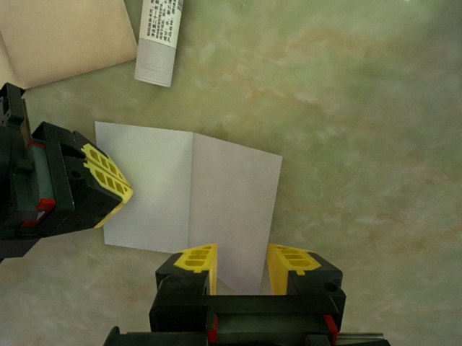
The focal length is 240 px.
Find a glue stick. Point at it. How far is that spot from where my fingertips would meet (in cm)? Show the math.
Where the fingertips would meet: pixel (242, 251), depth: about 17.8 cm
Glue stick: pixel (156, 24), depth: about 15.8 cm
Ahead = object depth - fingertip depth = 15.8 - 17.8 = -2.0 cm
Right of the fingertips: about -5.7 cm
Down from the fingertips: about -15.4 cm
Straight-line distance = sqrt(ahead^2 + right^2 + down^2) = sqrt((-2.0)^2 + (-5.7)^2 + (-15.4)^2) = 16.5 cm
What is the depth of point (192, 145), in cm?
20.5
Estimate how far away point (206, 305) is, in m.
0.090
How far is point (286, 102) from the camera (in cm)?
19.0
